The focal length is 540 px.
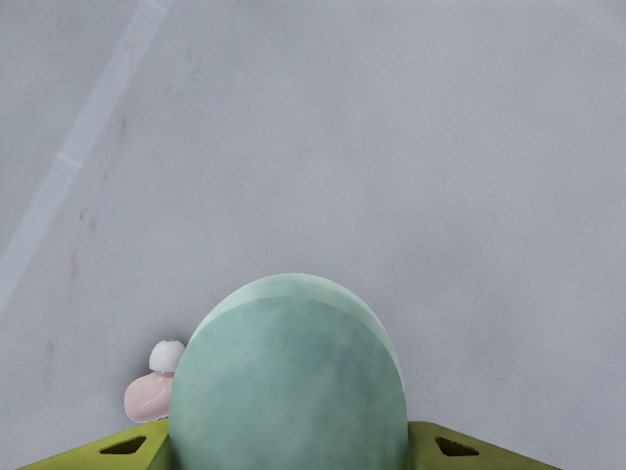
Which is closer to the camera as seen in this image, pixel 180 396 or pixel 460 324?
pixel 180 396

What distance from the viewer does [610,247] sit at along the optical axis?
178 millimetres

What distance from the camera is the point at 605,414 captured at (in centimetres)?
18.5

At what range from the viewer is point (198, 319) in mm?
181

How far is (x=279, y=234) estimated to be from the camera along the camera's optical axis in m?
0.177

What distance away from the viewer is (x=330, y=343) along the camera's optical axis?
3.35 inches

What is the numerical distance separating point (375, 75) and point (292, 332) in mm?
111

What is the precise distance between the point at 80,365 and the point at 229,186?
0.080 m

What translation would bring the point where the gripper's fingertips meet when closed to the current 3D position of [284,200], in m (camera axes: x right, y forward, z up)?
(-0.006, 0.073, 0.050)

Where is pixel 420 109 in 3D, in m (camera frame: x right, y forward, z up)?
(0.034, 0.172, 0.040)

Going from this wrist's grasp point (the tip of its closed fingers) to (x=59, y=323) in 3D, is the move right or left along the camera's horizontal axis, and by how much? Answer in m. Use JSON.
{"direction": "left", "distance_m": 0.082}

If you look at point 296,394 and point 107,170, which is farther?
point 107,170

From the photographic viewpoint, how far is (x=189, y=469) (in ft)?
0.294

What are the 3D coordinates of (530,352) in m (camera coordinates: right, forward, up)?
(0.074, 0.182, -0.040)

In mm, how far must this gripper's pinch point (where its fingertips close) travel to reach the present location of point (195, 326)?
86

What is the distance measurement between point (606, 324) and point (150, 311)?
15.4cm

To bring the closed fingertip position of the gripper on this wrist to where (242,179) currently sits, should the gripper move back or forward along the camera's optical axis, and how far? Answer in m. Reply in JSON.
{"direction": "forward", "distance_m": 0.072}

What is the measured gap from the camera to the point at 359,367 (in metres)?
0.085

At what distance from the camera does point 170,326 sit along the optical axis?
18.1cm

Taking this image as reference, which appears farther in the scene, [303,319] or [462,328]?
[462,328]

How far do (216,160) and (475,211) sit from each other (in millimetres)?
86

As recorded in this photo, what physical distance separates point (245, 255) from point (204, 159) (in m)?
0.034

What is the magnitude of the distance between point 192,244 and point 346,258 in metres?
0.051

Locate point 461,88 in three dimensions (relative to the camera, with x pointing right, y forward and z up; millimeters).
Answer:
(47, 171, 47)

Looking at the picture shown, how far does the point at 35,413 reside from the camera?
18.5 cm
